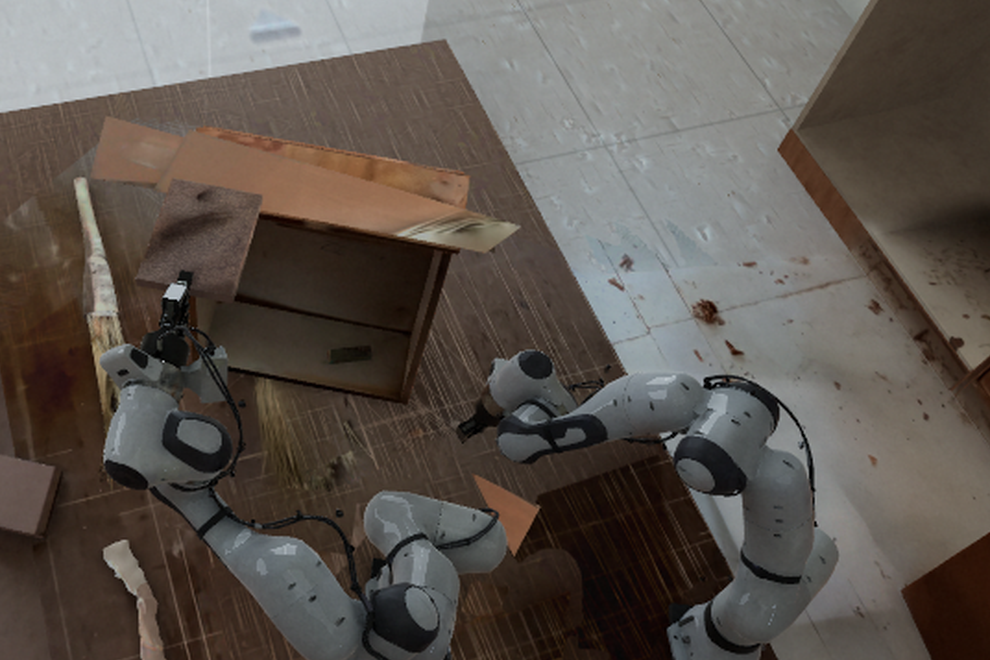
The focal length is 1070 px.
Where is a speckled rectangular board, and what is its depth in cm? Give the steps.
Pixel: (222, 243)
Endpoints: (154, 227), (247, 254)
Apparent size = sqrt((247 - 154)^2 + (254 - 227)^2) = 97 px
Real size ≈ 16.1 cm
Depth = focal length * real size / apparent size = 1070 * 16.1 / 97 = 177.6 cm
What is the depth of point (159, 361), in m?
1.570
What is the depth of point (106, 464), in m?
1.509
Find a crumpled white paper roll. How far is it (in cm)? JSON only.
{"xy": [148, 627], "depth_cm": 208.5}
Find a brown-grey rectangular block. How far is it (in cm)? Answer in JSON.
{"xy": [23, 498], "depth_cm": 221.0}
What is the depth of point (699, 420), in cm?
175.9
